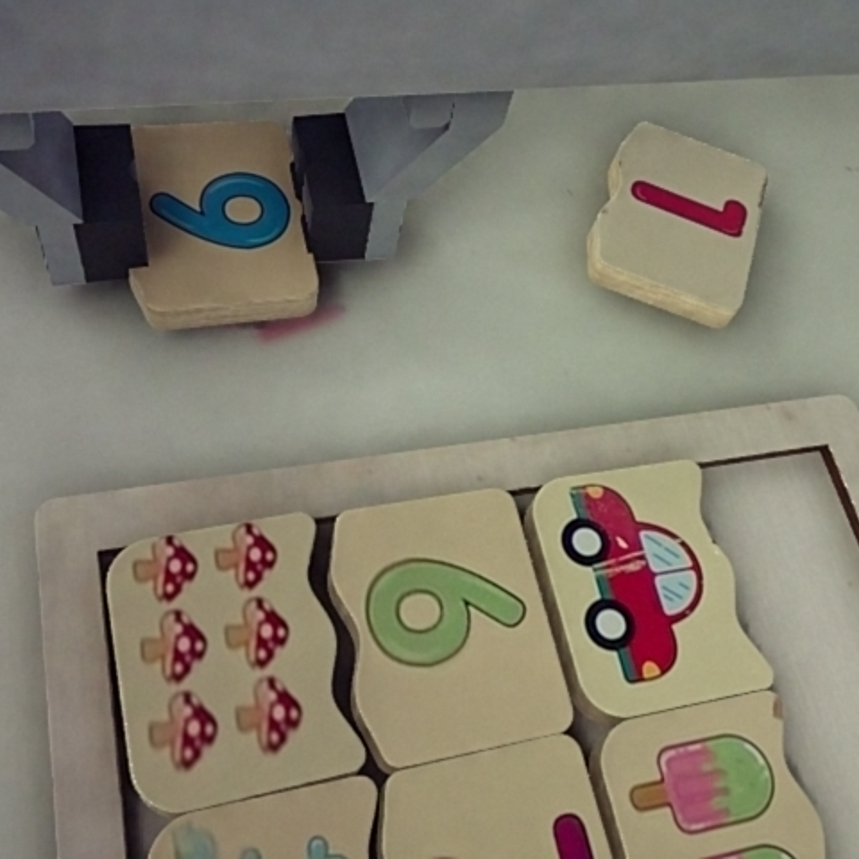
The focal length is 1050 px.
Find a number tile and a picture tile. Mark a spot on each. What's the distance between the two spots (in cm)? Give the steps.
Number tile: at (425, 668), depth ≈ 13.9 cm
Picture tile: at (260, 716), depth ≈ 13.2 cm
Gap across the image ≈ 2.1 cm
Depth gap = 13.9 - 13.2 = 0.7 cm
Distance = sqrt(gap across the image^2 + depth gap^2) = sqrt(2.1^2 + 0.7^2) = 2.2 cm
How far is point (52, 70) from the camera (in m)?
0.11
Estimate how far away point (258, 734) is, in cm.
13.1
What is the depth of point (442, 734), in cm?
13.5
